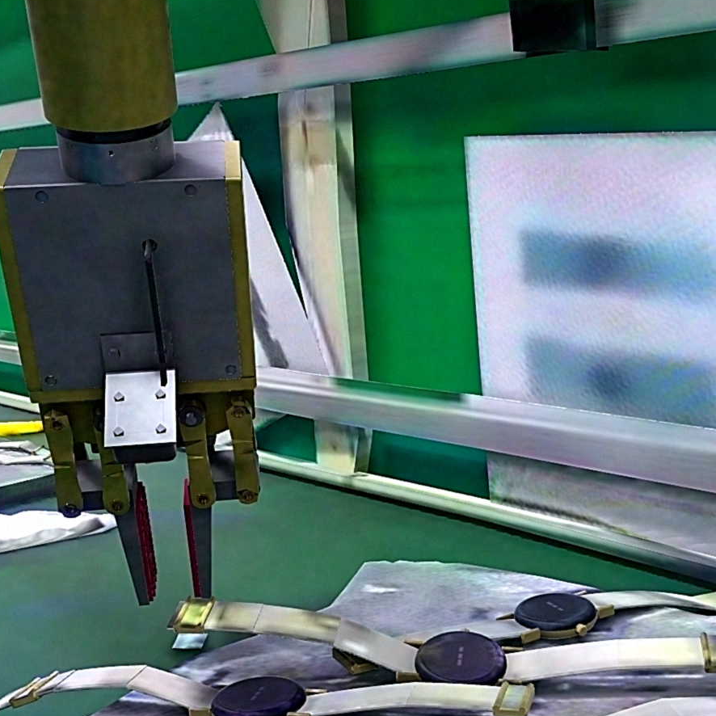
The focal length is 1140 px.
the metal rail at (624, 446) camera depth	59.1 centimetres
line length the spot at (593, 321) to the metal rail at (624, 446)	6.8 centimetres
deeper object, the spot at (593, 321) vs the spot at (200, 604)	The spot at (593, 321)
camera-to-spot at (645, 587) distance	57.2 centimetres
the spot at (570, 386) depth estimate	62.2 centimetres
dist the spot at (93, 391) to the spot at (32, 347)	3.0 centimetres
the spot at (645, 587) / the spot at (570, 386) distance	11.7 centimetres
